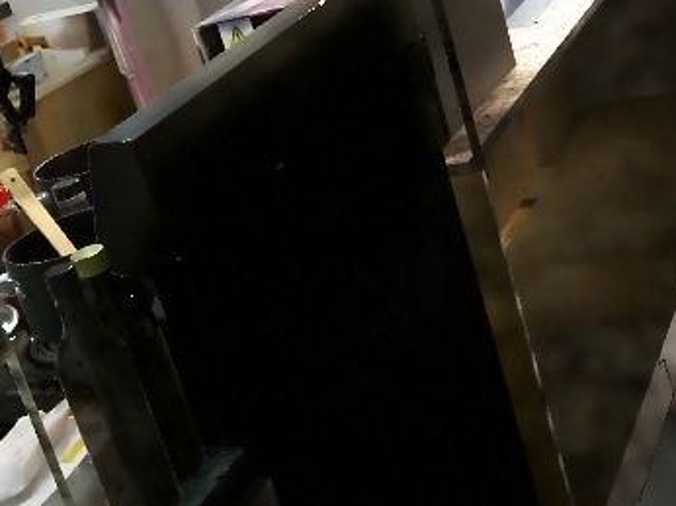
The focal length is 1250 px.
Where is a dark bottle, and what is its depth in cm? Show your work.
Position in the image: (88, 381)
Opposite edges: (76, 426), (146, 400)
Span in the image = √((146 − 76)² + (426 − 400)²) = 75 px
Real span ≈ 7.1 cm
Depth = focal length × real span / span in the image = 1250 × 7.1 / 75 = 118.3 cm
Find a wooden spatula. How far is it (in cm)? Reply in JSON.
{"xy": [57, 235], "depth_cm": 162.5}
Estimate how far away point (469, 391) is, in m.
1.877
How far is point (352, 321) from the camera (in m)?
1.587
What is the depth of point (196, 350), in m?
1.286
